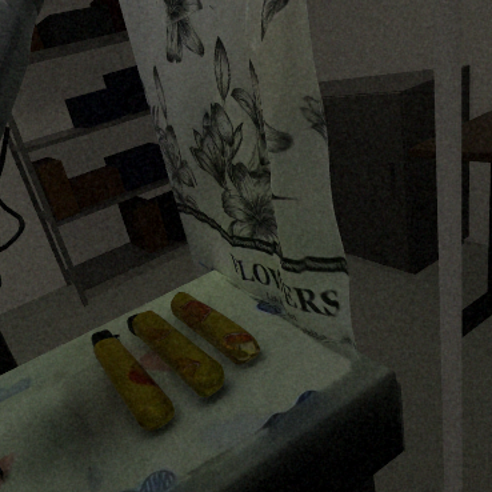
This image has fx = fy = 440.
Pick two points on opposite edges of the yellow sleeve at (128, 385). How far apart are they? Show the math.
Real size ≈ 4.9 cm
Opposite edges: (118, 393), (146, 372)
Apparent size = √((146 - 118)² + (393 - 372)²) = 35 px
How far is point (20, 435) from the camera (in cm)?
63.4
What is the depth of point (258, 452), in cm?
50.9
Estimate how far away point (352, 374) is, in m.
0.584
